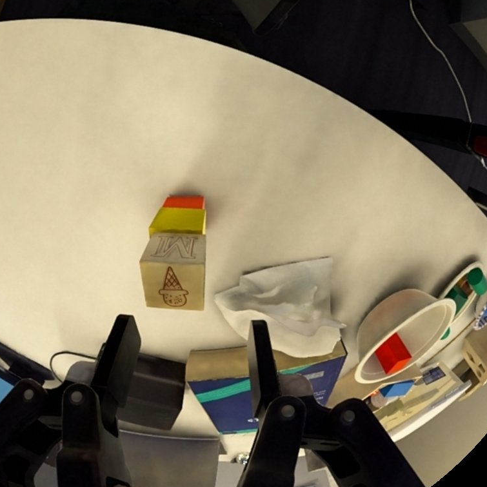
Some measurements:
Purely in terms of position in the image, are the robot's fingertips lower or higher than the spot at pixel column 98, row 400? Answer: In the image, the robot's fingertips appear higher than the spot at pixel column 98, row 400.
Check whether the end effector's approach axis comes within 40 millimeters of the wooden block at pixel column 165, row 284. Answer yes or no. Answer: Yes.
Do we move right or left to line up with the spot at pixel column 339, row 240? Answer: Going by the photo, right.
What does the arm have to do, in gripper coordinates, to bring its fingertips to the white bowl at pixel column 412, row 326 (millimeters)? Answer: The gripper should go 293 millimeters to the right, 163 millimeters down and 87 millimeters forward.
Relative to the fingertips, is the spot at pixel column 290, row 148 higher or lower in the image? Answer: The spot at pixel column 290, row 148 is higher in the image.
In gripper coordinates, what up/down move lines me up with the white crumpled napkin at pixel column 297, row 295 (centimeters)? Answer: For the arm to point straight at the white crumpled napkin at pixel column 297, row 295, its up/down shift in the tool frame is 7.7 centimeters down.
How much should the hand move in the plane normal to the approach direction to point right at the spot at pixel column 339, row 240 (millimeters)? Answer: The sideways and vertical offset from the gripper's axis to the spot at pixel column 339, row 240 is 124 millimeters to the right and 16 millimeters down.
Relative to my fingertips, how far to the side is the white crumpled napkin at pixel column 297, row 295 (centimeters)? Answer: I'd say 9.1 centimeters to the right.
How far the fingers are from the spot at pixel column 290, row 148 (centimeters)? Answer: About 14.0 centimeters from the spot at pixel column 290, row 148.
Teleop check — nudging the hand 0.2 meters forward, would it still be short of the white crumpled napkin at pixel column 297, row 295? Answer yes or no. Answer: No.
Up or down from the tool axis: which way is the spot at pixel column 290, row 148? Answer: To aim directly at the spot at pixel column 290, row 148, the end effector must shift, in its own frame, up.
